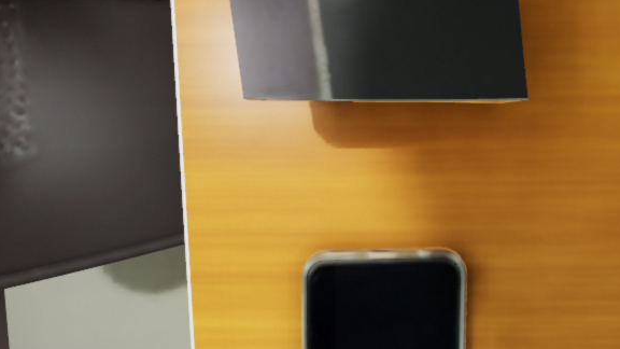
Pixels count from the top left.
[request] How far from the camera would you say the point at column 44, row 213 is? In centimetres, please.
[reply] Roughly 68.6 centimetres.
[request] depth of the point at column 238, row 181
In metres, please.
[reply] Roughly 0.244 metres.
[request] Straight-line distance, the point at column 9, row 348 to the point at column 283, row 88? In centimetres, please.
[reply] Roughly 124.6 centimetres.
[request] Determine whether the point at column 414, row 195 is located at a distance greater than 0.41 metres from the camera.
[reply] No.
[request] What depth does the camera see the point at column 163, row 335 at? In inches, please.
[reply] Roughly 43.1 inches.
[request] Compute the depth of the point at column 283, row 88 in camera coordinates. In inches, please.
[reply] Roughly 6.5 inches.
